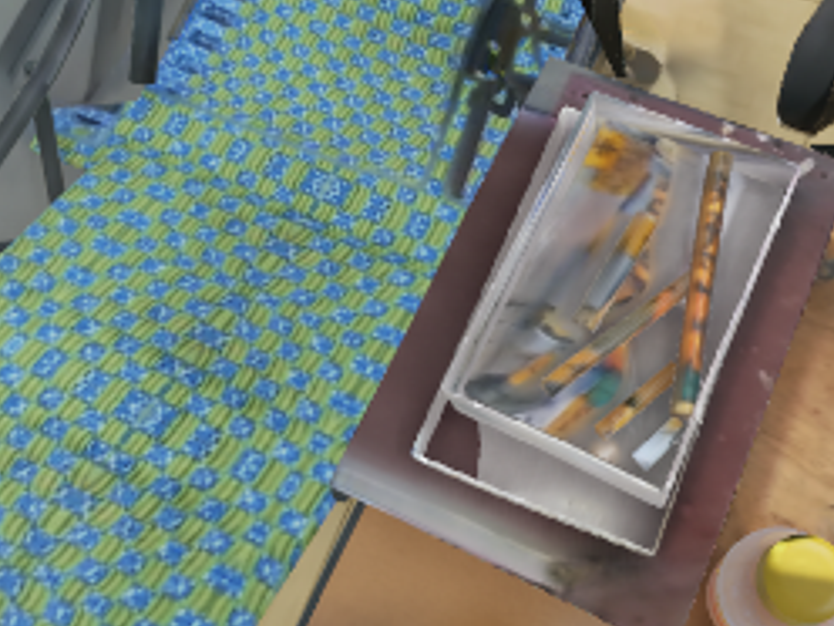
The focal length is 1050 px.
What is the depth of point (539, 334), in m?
0.482
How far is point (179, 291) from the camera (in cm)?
107.1
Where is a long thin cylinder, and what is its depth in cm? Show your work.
Location: (717, 180)
Endpoints: (682, 420), (720, 151)
Apparent size = sqrt((720 - 682)**2 + (420 - 151)**2) = 272 px
Actual size ~ 12.9 cm
Distance from the camera = focal length * actual size / apparent size = 1050 * 12.9 / 272 = 49.8 cm
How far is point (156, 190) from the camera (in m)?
1.158
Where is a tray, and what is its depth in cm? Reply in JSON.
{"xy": [590, 496], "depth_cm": 48.1}
